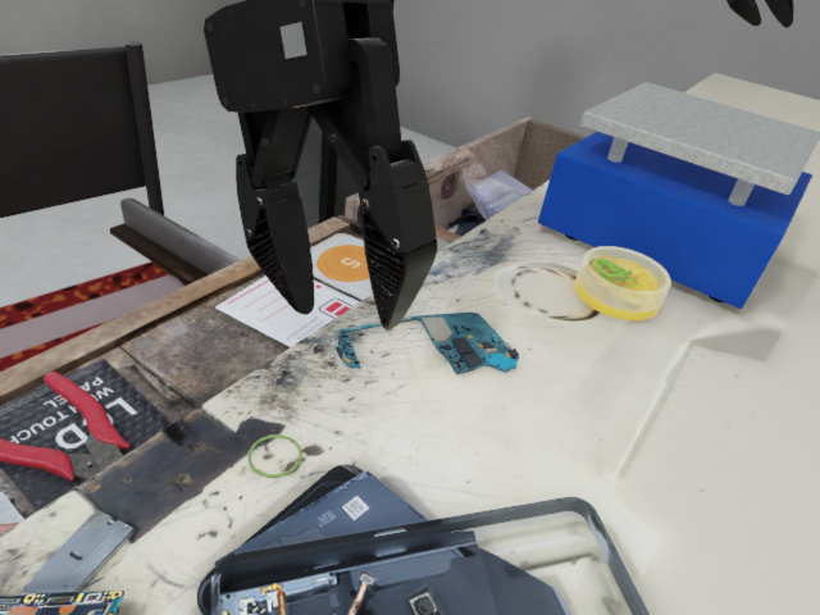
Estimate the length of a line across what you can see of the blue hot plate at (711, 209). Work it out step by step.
Physical span: about 18.0 cm
Edge pixels: (583, 138), (789, 226)
Span in pixels = sqrt((789 - 583)^2 + (226 - 138)^2) = 224 px
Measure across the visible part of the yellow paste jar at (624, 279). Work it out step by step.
Physical span: about 6.4 cm
Edge pixels: (581, 263), (666, 295)
Span in pixels = sqrt((666 - 581)^2 + (295 - 263)^2) = 91 px
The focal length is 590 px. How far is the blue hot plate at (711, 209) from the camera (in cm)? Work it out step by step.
Depth = focal length * physical span / span in pixels = 590 * 18.0 / 224 = 47.4 cm
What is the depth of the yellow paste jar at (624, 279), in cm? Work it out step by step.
Depth = focal length * physical span / span in pixels = 590 * 6.4 / 91 = 41.5 cm
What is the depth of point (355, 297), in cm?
57.2
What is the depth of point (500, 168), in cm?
103.4
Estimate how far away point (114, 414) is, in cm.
41.6
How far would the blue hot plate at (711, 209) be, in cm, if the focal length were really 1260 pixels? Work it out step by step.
Depth = focal length * physical span / span in pixels = 1260 * 18.0 / 224 = 101.2 cm
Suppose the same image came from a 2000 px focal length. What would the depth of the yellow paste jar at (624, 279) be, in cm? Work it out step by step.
Depth = focal length * physical span / span in pixels = 2000 * 6.4 / 91 = 140.7 cm
